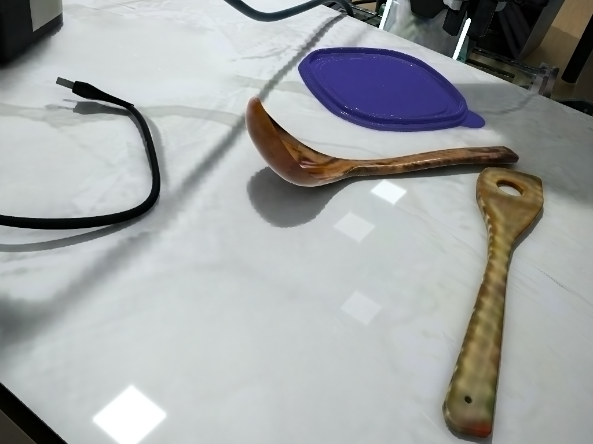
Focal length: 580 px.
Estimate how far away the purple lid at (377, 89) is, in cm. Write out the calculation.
True span ≈ 17.4 cm
Endpoints: (305, 85), (460, 94)
Span in pixels = sqrt((460 - 305)^2 + (94 - 85)^2) = 155 px
Depth = focal length * true span / span in pixels = 580 * 17.4 / 155 = 65.1 cm
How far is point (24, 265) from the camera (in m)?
0.352
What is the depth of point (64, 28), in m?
0.611
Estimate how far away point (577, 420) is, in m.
0.334
